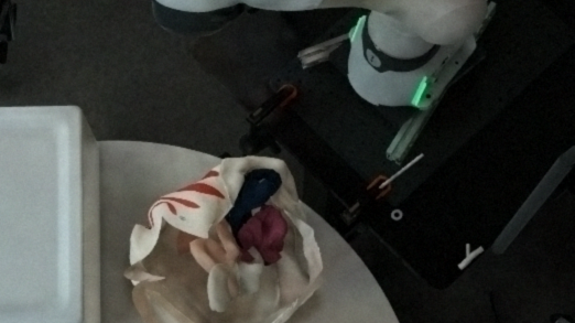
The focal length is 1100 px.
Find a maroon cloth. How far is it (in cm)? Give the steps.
Position in the image: (269, 234)
Endpoints: (239, 230), (284, 237)
Apparent size = √((284 − 239)² + (237 − 230)²) = 46 px
Physical size ≈ 7.0 cm
Depth = focal length × physical size / apparent size = 1100 × 7.0 / 46 = 167.4 cm
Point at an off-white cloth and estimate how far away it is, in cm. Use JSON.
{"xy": [217, 297], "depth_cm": 163.7}
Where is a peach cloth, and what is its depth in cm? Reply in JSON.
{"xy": [205, 251], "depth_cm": 166.1}
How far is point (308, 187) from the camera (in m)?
2.16
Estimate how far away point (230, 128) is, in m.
2.70
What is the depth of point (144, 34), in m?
2.77
